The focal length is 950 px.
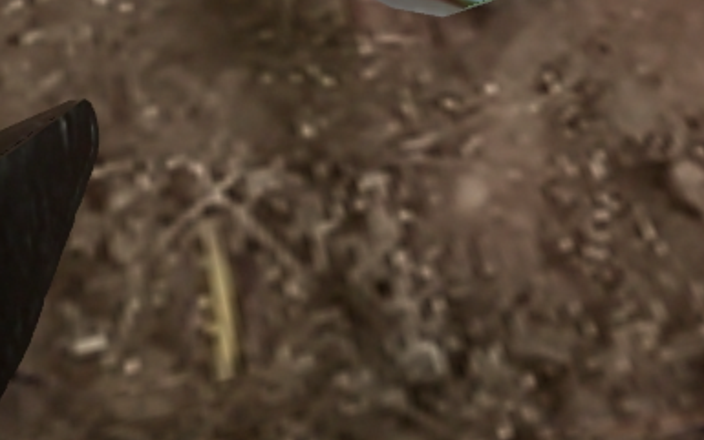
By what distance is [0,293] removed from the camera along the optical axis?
96mm

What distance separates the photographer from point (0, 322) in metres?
0.096

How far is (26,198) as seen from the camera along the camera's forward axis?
10.3 centimetres

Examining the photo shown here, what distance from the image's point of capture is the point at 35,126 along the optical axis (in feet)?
0.358

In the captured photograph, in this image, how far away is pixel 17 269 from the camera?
0.100 metres
